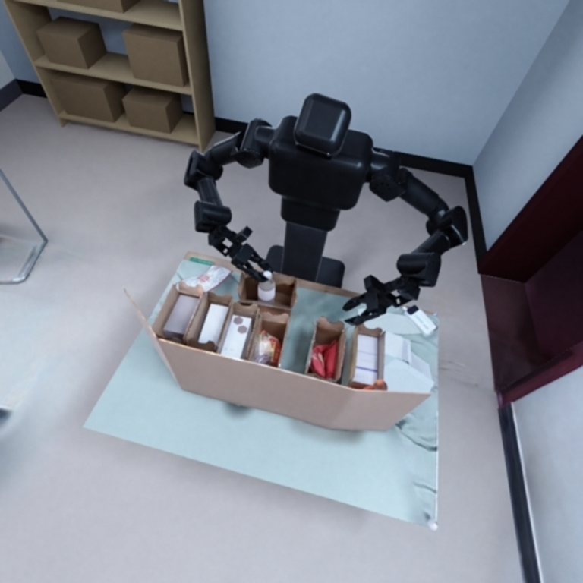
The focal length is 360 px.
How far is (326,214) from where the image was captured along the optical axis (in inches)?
53.01

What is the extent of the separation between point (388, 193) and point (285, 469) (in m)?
0.989

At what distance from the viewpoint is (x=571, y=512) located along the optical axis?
4.455 feet

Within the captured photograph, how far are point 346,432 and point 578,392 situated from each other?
98.3 centimetres

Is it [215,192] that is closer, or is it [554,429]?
[215,192]

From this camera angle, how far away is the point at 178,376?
47.02 inches

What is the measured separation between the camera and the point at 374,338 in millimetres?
1370

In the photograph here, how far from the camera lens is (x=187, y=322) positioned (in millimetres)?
1331

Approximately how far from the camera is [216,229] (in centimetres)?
124.1

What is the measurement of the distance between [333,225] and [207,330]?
633mm

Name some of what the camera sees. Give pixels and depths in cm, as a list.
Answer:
- large brown cardboard sheet [272, 393]: 112.3 cm
- white sheet [392, 348]: 145.5 cm
- light green tablecloth [143, 416]: 125.7 cm
- brown cardboard box [351, 361]: 128.2 cm
- clear water bottle [269, 294]: 139.1 cm

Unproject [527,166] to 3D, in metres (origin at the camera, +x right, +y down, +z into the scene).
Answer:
(1.436, -0.761, 2.165)

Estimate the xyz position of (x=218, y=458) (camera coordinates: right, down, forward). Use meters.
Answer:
(-0.247, 0.565, 1.199)

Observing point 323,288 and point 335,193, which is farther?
point 323,288

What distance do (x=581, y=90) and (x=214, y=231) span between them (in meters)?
2.003

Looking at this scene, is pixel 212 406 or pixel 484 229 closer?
pixel 212 406

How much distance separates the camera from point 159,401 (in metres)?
1.291

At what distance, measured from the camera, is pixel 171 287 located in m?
1.342
